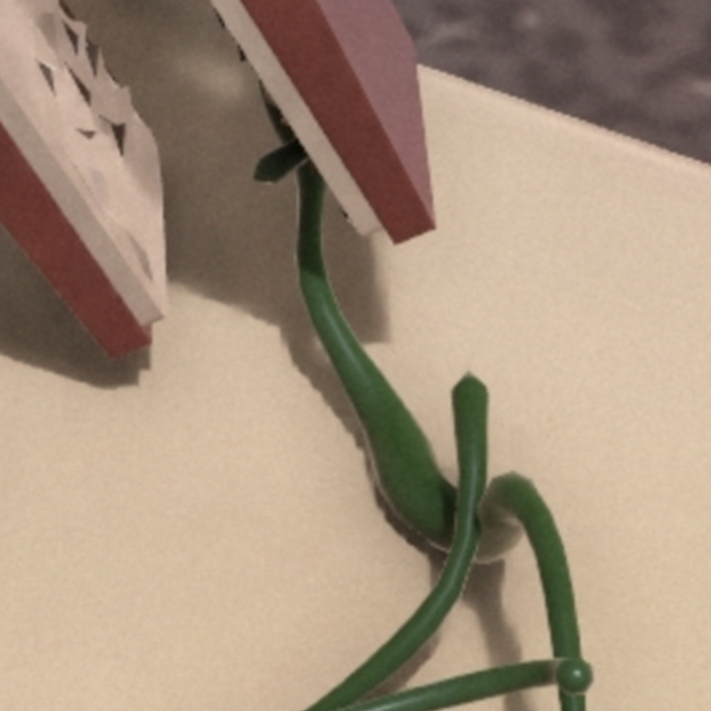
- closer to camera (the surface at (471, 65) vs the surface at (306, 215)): The surface at (306, 215).
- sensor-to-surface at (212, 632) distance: 38.6 centimetres.
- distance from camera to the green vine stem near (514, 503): 37.6 centimetres.
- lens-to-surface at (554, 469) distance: 40.2 centimetres.
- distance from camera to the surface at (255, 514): 39.6 centimetres.
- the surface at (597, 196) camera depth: 42.7 centimetres.
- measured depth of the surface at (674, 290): 41.8 centimetres.
